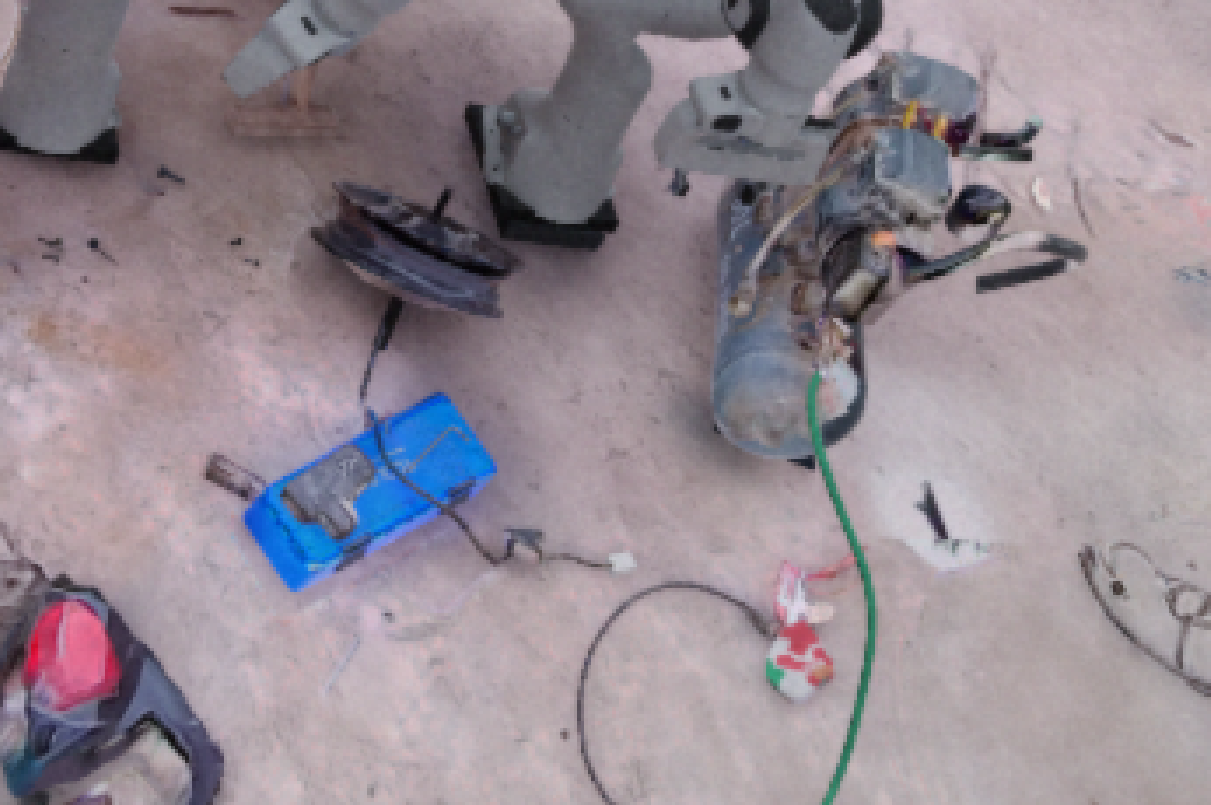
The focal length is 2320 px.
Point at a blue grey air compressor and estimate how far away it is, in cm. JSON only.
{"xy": [894, 187], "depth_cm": 271.5}
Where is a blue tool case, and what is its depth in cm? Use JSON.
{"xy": [281, 530], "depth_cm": 250.9}
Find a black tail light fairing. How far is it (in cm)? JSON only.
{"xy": [78, 694], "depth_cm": 233.0}
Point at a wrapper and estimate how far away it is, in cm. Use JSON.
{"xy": [796, 649], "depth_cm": 277.5}
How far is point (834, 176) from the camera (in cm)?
278.6
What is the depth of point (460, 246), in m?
2.72
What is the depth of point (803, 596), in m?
2.83
